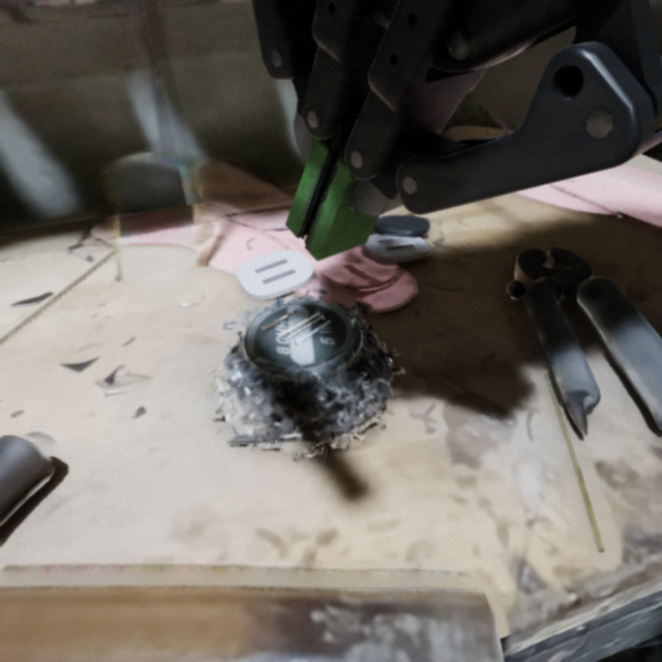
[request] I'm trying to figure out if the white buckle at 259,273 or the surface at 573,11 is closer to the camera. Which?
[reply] surface at 573,11
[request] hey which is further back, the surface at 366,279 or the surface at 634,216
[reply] surface at 634,216
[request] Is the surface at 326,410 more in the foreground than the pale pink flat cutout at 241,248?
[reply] Yes
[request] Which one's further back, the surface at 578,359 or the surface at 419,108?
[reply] surface at 578,359
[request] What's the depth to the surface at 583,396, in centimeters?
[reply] 22.8
